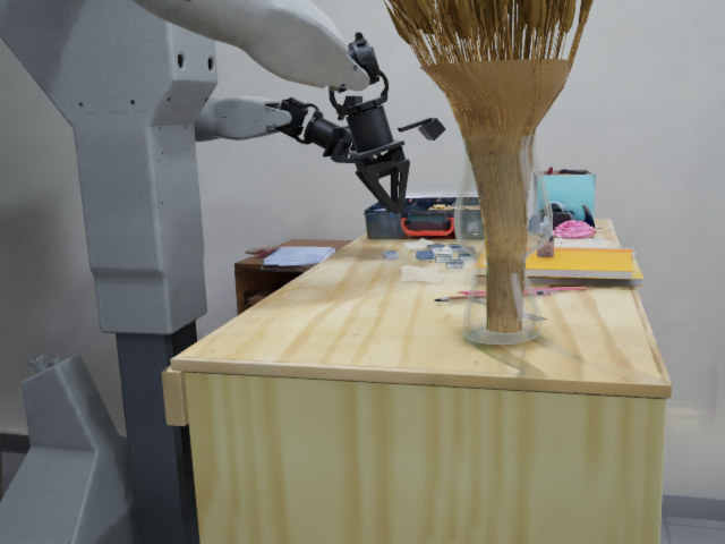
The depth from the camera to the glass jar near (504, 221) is 0.7 metres.
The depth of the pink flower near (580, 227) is 1.2 metres.
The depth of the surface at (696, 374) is 2.0 metres.
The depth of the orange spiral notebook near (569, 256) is 1.0 metres.
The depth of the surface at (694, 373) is 2.0 metres.
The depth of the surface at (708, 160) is 1.9 metres.
